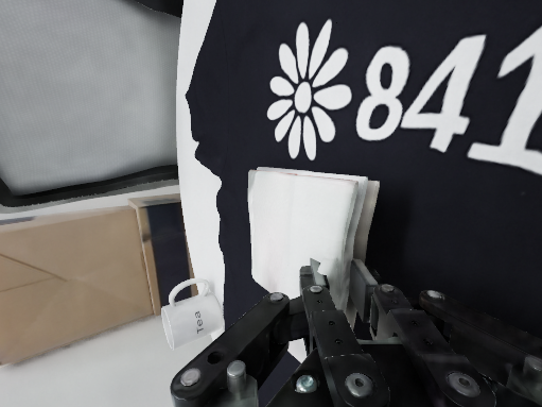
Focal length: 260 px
### For a two-finger grasp, how wide is the white mug?
Around 12.0 centimetres, I'd say.

### Hey, which is nearer the camera, the cardboard box at pixel x=59, y=266 or the white mug?
The white mug, by the look of it.

